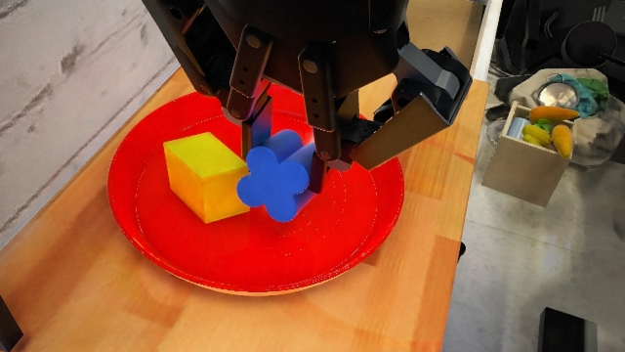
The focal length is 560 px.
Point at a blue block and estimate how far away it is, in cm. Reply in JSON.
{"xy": [283, 175], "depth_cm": 28.7}
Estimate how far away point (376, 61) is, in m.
0.20
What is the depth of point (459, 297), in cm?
100.1
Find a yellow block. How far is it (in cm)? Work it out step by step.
Location: (202, 158)
Opposite edges: (199, 133), (219, 219)
Span in the image = sqrt((219 - 199)**2 + (219 - 133)**2) = 88 px
Actual span ~ 5.3 cm
Depth = focal length * actual span / span in the image = 560 * 5.3 / 88 = 33.7 cm
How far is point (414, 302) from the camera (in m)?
0.31
